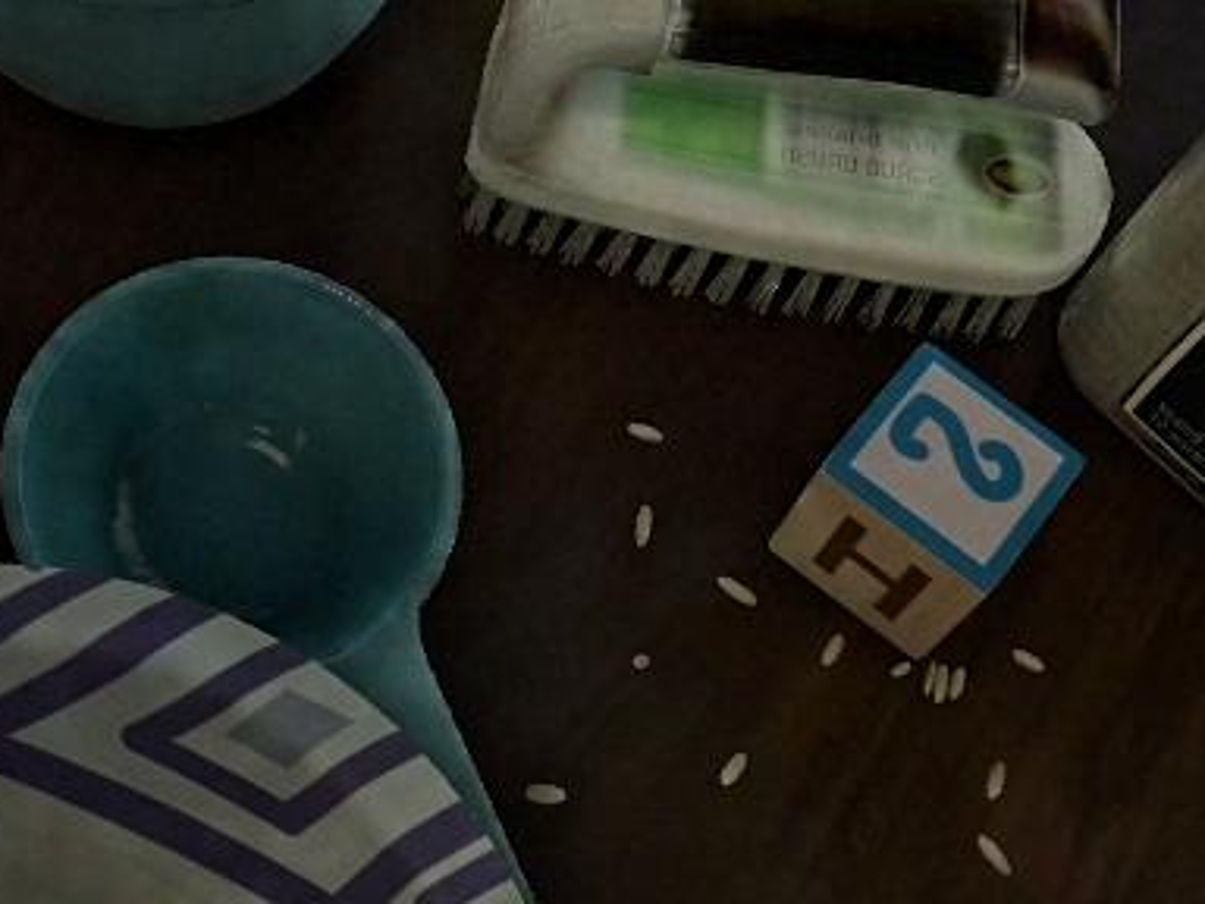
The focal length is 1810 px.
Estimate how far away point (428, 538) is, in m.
0.255
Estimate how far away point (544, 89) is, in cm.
27.1
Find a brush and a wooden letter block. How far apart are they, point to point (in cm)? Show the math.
Brush: at (760, 152), depth ≈ 29.1 cm
Wooden letter block: at (927, 450), depth ≈ 26.6 cm
Difference in the image plane ≈ 5.2 cm
Depth difference = 29.1 − 26.6 = 2.5 cm
Distance = √(difference in the image plane² + depth difference²) = √(5.2² + 2.5²) = 5.8 cm
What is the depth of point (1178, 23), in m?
0.356
